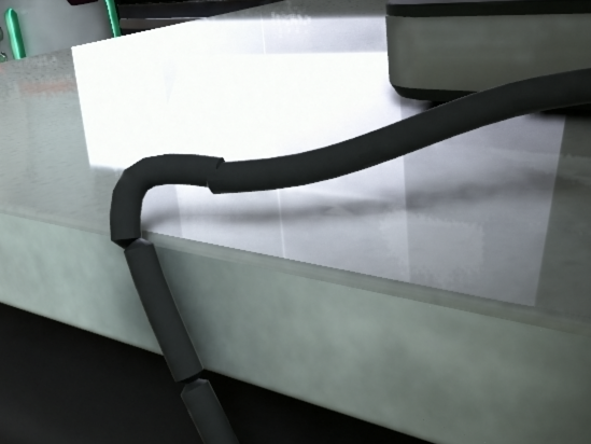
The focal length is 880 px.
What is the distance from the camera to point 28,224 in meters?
0.260

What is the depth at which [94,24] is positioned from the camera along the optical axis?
991 mm

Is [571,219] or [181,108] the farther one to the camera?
[181,108]

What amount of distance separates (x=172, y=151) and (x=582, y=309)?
0.180 metres

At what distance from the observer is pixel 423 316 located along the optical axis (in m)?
0.182

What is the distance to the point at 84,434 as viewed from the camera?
1.036 feet

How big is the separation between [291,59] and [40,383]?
24.4 cm

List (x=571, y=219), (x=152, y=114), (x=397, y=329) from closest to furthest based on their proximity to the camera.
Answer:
(x=397, y=329)
(x=571, y=219)
(x=152, y=114)

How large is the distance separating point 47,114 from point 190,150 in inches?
4.86

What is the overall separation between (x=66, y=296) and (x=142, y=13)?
1603 mm

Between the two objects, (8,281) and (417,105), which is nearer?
(8,281)

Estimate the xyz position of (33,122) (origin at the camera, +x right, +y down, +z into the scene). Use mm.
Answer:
(-118, -45, 390)

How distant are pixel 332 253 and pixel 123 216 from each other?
5.3cm

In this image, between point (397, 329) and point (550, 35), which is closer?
point (397, 329)

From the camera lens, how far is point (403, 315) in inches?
7.30

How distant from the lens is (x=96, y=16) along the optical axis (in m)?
0.994

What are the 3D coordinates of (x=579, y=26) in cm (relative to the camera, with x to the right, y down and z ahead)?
(8.8, -6.1, 28.3)

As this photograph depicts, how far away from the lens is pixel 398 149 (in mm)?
202

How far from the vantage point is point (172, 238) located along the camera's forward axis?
22.4 centimetres

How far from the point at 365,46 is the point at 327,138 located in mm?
215

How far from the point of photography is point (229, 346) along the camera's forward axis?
8.72 inches

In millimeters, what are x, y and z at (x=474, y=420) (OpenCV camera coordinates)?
(36, 40, 183)

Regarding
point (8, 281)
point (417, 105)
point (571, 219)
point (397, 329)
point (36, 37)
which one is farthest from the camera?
point (36, 37)
